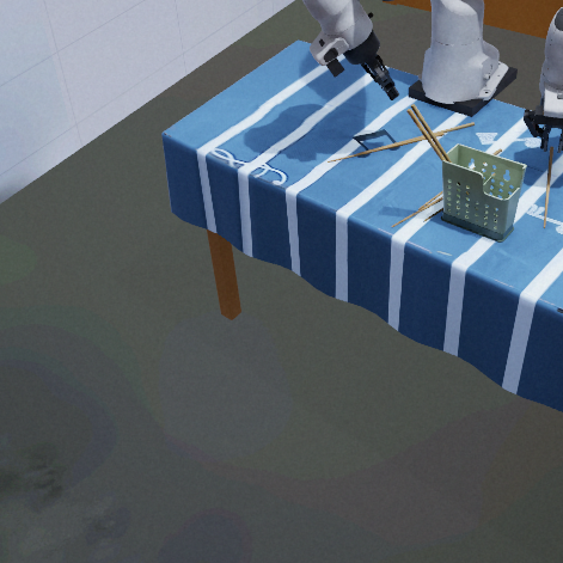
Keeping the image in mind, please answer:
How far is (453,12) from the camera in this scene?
1.839 metres

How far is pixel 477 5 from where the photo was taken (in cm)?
184.6

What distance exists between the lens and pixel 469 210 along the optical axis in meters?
1.647

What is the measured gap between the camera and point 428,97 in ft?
6.563

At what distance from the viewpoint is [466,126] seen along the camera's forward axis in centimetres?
193.0

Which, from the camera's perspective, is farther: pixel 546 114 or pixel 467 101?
pixel 467 101

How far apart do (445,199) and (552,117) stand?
0.816ft

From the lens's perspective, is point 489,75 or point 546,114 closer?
point 546,114

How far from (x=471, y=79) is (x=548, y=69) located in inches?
13.37

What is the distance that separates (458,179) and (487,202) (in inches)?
2.64

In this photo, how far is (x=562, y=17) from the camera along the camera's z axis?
153.4cm

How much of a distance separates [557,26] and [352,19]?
0.370 m

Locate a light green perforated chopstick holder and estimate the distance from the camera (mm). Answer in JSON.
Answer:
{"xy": [460, 172], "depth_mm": 1594}

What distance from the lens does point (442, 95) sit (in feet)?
6.467

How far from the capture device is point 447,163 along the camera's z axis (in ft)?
5.240

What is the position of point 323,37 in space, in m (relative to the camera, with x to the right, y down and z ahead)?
(0.083, -0.488, 1.688)

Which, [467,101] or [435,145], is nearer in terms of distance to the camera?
[435,145]

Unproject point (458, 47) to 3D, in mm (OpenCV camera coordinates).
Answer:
(390, -519, 1892)
